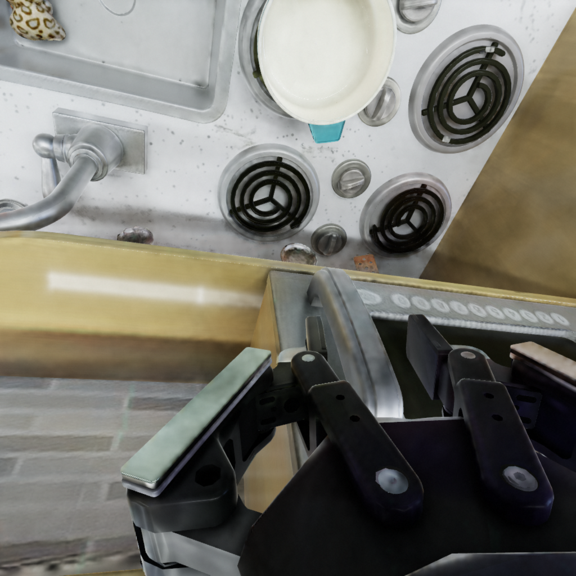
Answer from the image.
1. Compare the depth of point (175,473) and the tap spout at (42,209); which is closer to the camera?
point (175,473)
2. Compare the depth of the tap lever at (49,179) and the stove knob at (345,181); which is closer to the camera?
the tap lever
3. Compare the depth of point (540,383) and point (153,106); which is closer to the camera?
point (540,383)
4. Compare the depth of point (427,521) and point (77,98); which is closer to the camera?
point (427,521)
5. Compare the depth of point (513,36) and point (279,436); which is closer to the camera?
point (279,436)
6. The tap lever at (49,179) and point (540,383): distance (cm)? Roughly is fine. Spell it out.
forty-four centimetres
7. For the log: distance between the stove knob at (345,181) and point (77,98) (cm)? Roughly is fine. Spell it out.
thirty-two centimetres
